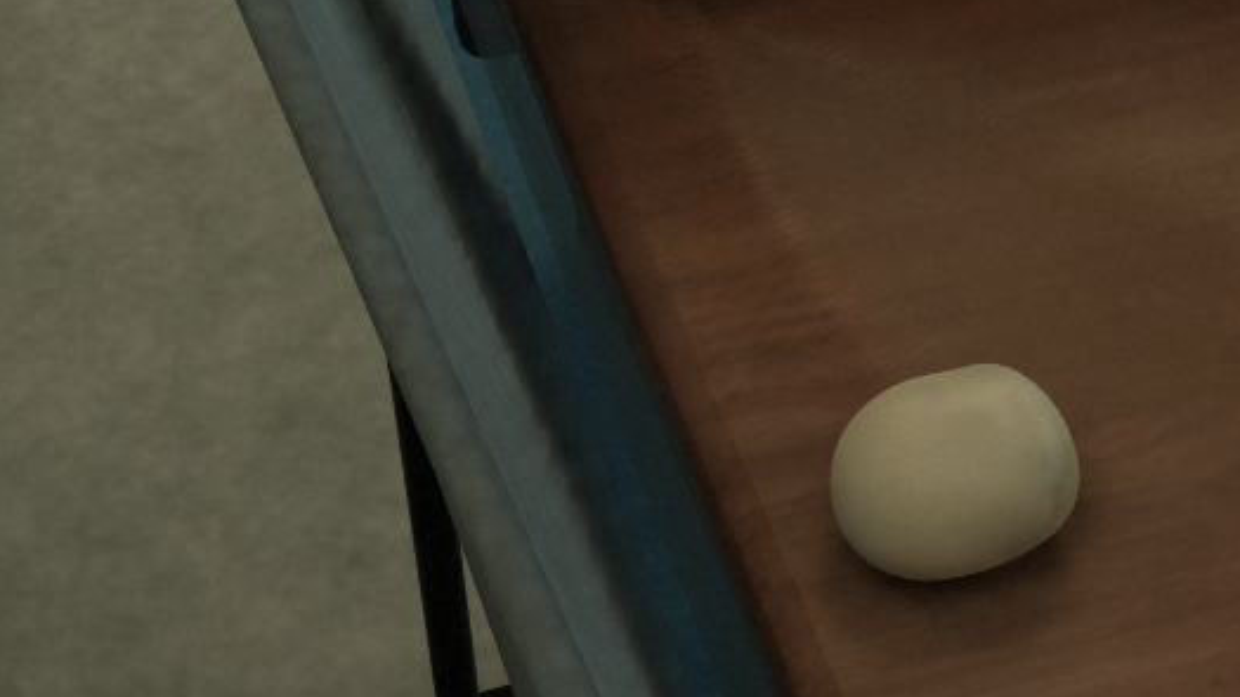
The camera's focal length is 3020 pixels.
Measured across, the cream coloured toy food comes to 53 mm.
The photo places the cream coloured toy food at a depth of 641 mm.
